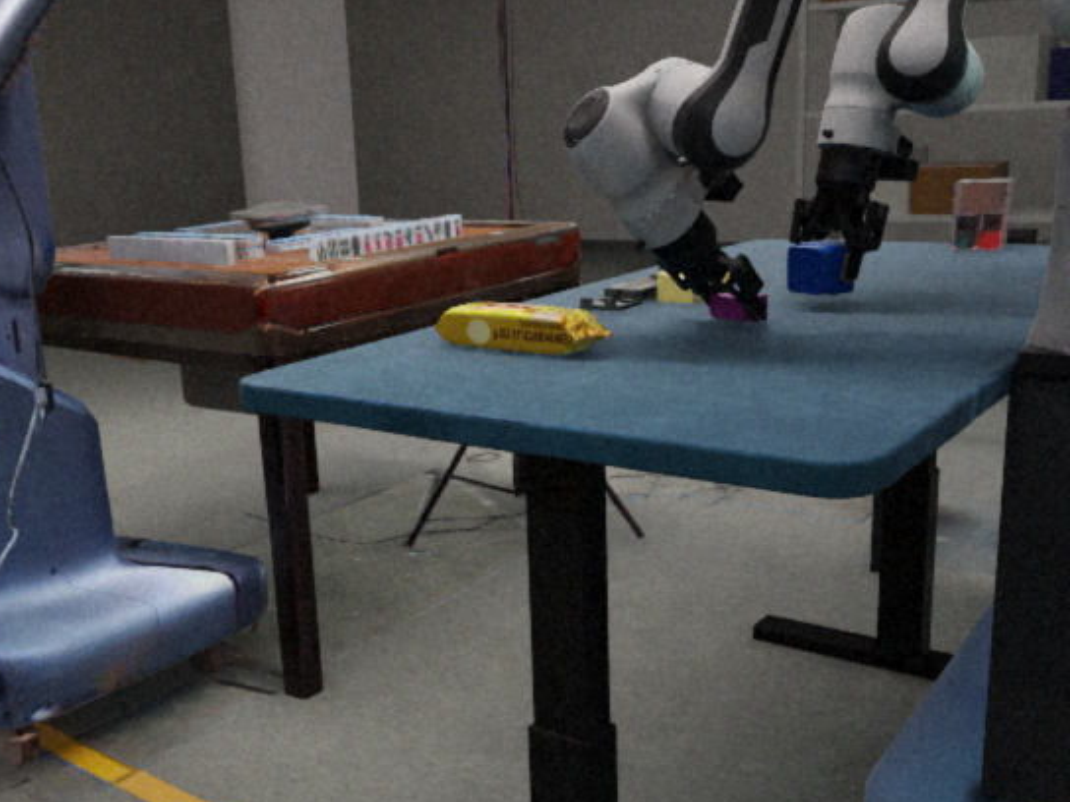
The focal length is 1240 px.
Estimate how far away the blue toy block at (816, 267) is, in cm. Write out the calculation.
Actual size ≈ 6.9 cm
Opposite edges: (786, 267), (841, 267)
Size in the image = 841 - 786 = 55 px
Distance = focal length * actual size / size in the image = 1240 * 6.9 / 55 = 155.6 cm
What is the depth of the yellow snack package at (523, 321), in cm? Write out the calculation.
Actual size ≈ 5.5 cm
Opposite edges: (521, 351), (525, 304)
Size in the image = sqrt((525 - 521)^2 + (351 - 304)^2) = 47 px
Distance = focal length * actual size / size in the image = 1240 * 5.5 / 47 = 145.1 cm
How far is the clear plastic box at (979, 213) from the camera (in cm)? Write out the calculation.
Actual size ≈ 9.0 cm
Opposite edges: (952, 211), (1009, 216)
Size in the image = sqrt((1009 - 952)^2 + (216 - 211)^2) = 57 px
Distance = focal length * actual size / size in the image = 1240 * 9.0 / 57 = 195.8 cm
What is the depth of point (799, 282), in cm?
159.9
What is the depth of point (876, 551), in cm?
272.3
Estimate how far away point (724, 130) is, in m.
1.267
